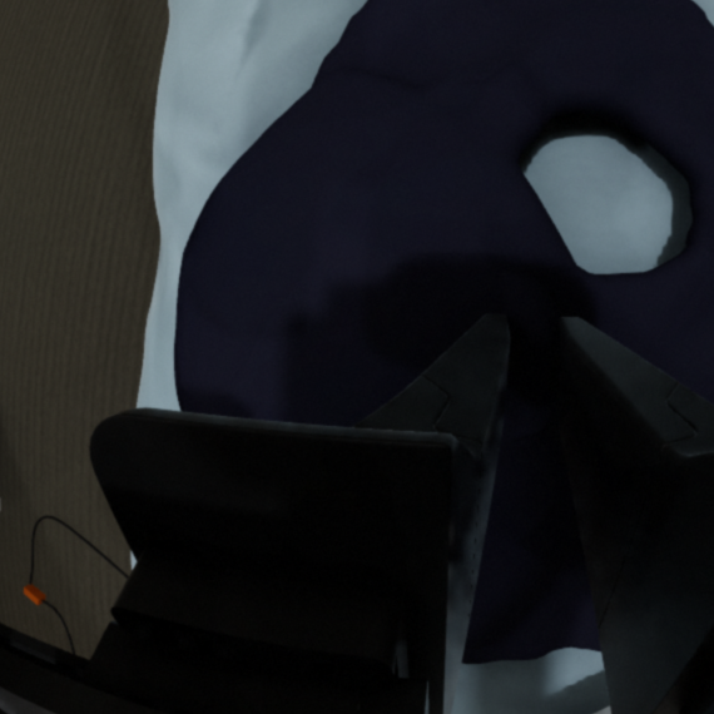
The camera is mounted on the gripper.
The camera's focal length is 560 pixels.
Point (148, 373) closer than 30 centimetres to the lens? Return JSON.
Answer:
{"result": true}
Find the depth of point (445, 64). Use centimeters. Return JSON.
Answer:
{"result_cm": 14.0}
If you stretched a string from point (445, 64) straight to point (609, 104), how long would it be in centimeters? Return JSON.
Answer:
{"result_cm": 4.7}
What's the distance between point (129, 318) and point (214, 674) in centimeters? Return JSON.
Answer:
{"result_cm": 123.7}
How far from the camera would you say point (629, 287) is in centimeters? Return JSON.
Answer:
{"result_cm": 12.1}
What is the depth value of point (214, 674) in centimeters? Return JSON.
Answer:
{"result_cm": 4.1}
